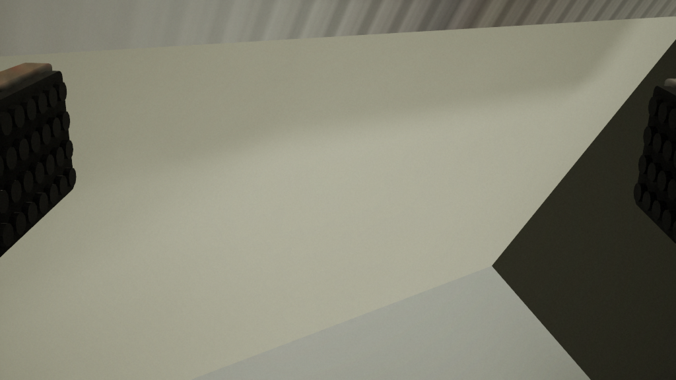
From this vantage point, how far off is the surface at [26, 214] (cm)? 10.3
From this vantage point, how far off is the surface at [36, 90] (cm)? 10.7
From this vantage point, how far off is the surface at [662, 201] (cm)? 11.0
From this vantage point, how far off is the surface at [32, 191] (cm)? 10.6
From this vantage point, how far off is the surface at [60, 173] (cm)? 11.6
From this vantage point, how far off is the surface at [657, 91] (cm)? 11.4
